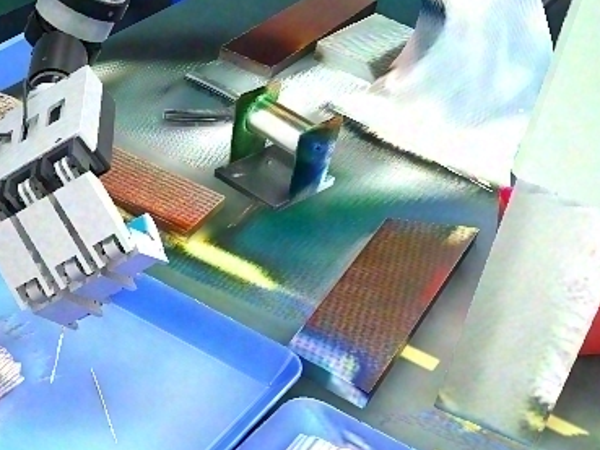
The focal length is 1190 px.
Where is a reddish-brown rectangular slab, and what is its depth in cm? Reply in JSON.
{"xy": [366, 337], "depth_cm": 106.5}
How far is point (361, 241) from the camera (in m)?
1.226
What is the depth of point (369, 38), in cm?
157.9
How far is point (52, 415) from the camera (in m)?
0.942
